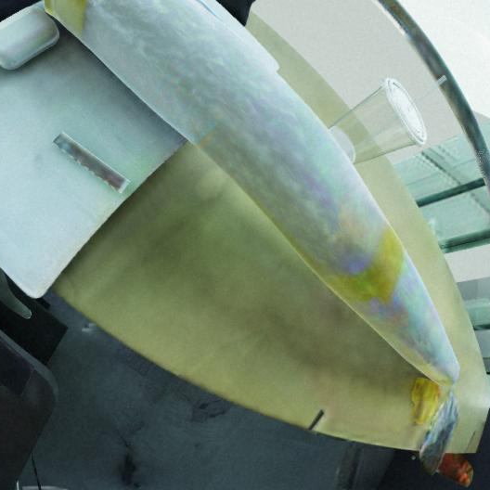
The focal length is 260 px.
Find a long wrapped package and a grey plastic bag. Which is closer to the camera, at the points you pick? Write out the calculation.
Long wrapped package: pixel (218, 121), depth: about 14.0 cm
Grey plastic bag: pixel (431, 448), depth: about 34.5 cm
Depths: 14.0 < 34.5
Answer: long wrapped package
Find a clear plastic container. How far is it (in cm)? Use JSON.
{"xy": [415, 127], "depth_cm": 25.2}
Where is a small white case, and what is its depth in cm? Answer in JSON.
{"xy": [19, 42], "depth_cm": 10.1}
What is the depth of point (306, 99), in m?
0.341
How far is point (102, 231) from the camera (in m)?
0.171
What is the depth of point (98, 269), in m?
0.164
